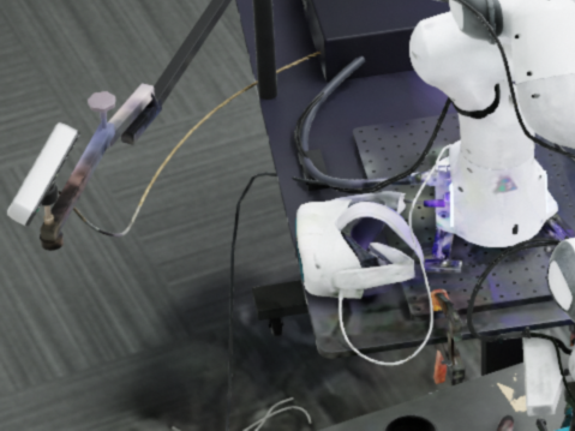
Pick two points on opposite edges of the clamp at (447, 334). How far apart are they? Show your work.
Actual size ≈ 13.0 cm
Edge pixels: (447, 294), (449, 380)
Apparent size = √((449 - 447)² + (380 - 294)²) = 86 px
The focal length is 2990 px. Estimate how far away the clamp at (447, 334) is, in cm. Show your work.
Distance from the camera = focal length · actual size / apparent size = 2990 · 13.0 / 86 = 452.0 cm
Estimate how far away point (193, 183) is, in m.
5.88
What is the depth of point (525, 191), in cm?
448.4
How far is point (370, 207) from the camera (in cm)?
447.6
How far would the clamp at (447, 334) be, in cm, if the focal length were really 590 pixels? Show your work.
Distance from the camera = focal length · actual size / apparent size = 590 · 13.0 / 86 = 89.2 cm
